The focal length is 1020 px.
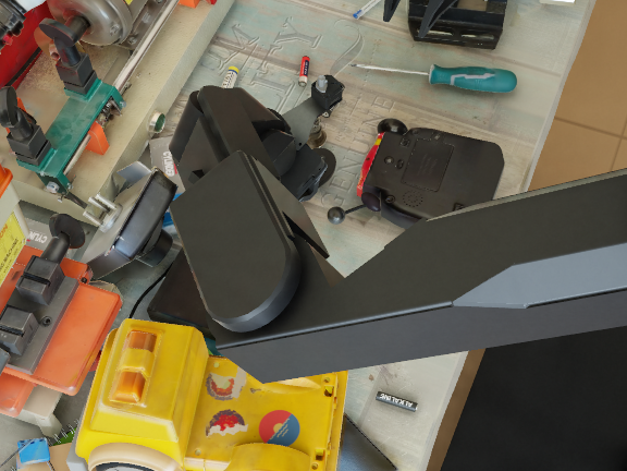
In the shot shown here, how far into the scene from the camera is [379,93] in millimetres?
1283

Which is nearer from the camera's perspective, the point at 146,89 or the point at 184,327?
the point at 184,327

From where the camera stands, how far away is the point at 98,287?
1100 mm

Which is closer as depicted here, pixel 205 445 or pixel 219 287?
pixel 219 287

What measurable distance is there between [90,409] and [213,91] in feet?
1.04

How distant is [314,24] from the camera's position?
1.35 meters

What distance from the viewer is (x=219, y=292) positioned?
2.487ft

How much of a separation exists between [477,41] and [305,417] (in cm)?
58.0

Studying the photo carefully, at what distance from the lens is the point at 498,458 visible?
1.59 metres

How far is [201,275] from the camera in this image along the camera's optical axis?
779 millimetres

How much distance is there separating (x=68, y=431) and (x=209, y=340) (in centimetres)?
17.5

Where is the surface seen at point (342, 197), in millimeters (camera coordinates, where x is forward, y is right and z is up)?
(1203, 34, 44)

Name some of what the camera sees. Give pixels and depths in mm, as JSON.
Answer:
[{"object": "blue tag", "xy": [28, 456], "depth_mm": 1011}, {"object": "black gadget", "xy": [433, 166], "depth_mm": 1167}, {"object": "teal screwdriver", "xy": [458, 77], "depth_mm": 1264}]

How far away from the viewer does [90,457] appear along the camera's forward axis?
94.6cm

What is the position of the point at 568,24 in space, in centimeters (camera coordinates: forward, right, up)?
(133.0, 33.3, 27.5)

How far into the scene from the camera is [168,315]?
109.8 centimetres

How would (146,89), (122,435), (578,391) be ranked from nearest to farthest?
(122,435)
(146,89)
(578,391)

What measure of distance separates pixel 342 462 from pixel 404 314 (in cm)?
38.7
